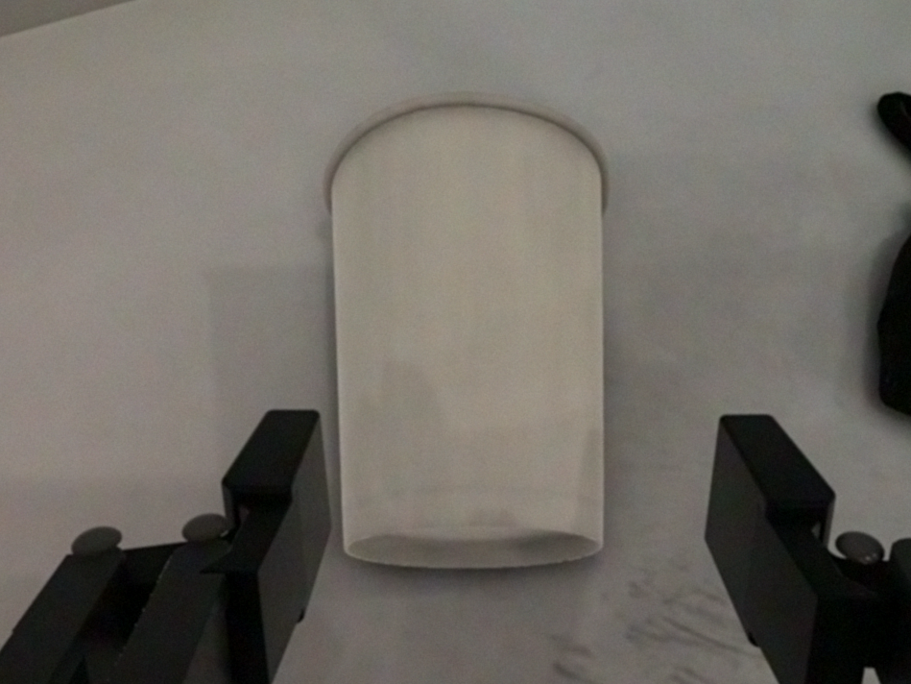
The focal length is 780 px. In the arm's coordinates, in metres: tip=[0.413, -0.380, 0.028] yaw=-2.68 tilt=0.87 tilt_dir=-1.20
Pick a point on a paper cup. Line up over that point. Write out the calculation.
Paper cup: at (472, 400)
Going straight down, the gripper lands at: (459, 603)
Gap right in the picture ≈ -0.003 m
Gap up in the picture ≈ 0.024 m
Picture right, in the arm's axes = (cos(yaw), sin(yaw)) = (cos(-2.68), sin(-2.68)) = (-0.895, -0.445)
Picture up, in the arm's axes = (-sin(yaw), cos(yaw)) = (0.445, -0.895)
Move = gap right · picture right + gap up · picture up = -0.003 · (-0.895, -0.445) + 0.024 · (0.445, -0.895) = (0.013, -0.020) m
Goal = tip + move = (0.413, -0.380) + (0.013, -0.020) = (0.426, -0.400) m
Distance to move = √(0.013² + (-0.020)²) = 0.024 m
Lined up before the move (within 0.02 m)? 0.024 ≥ 0.02, so no
